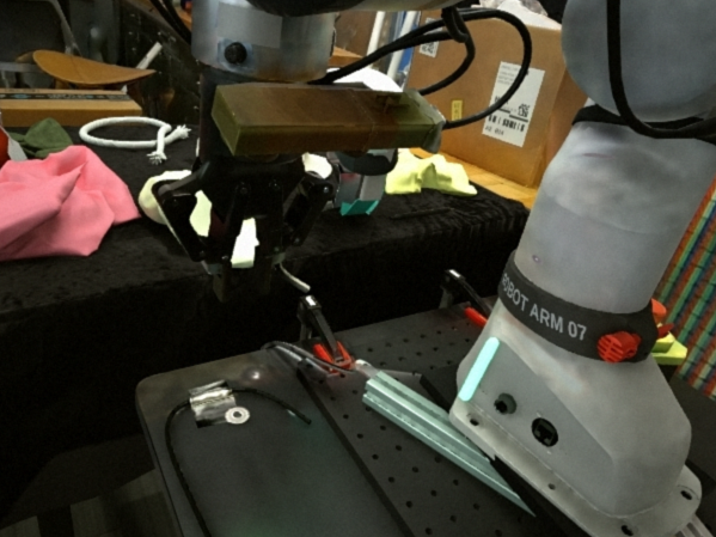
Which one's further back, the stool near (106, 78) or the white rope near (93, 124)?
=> stool
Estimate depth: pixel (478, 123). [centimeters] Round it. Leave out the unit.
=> 117
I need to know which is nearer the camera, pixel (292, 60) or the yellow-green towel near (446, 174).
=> pixel (292, 60)
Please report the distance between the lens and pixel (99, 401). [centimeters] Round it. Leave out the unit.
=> 61
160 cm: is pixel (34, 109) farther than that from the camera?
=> nope
